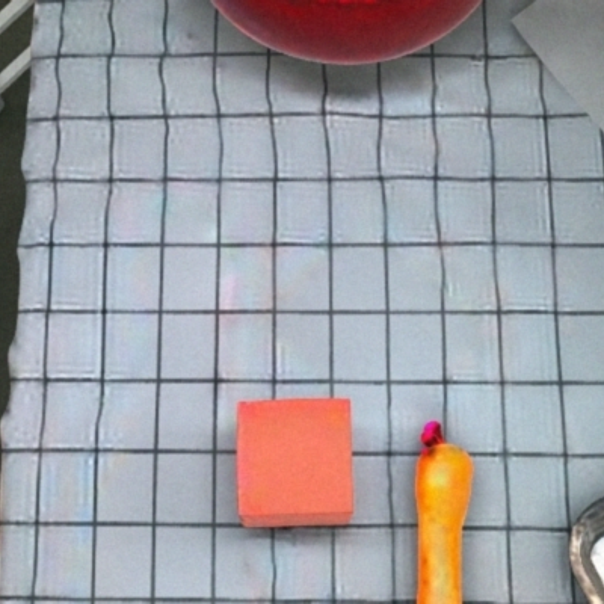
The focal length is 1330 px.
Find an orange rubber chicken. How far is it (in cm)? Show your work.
Position in the image: (443, 468)
Edges: (418, 512), (466, 512)
Size in pixels = 466 - 418 = 48 px
Actual size ≈ 3.0 cm
Distance = focal length × actual size / size in pixels = 1330 × 3.0 / 48 = 83.1 cm
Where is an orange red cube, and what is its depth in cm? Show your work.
Position in the image: (316, 456)
Edges: (237, 462), (351, 462)
Size in pixels = 351 - 237 = 114 px
Actual size ≈ 6.9 cm
Distance = focal length × actual size / size in pixels = 1330 × 6.9 / 114 = 80.5 cm
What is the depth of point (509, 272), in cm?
89.8
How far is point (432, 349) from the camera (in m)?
0.886
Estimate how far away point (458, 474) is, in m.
0.830
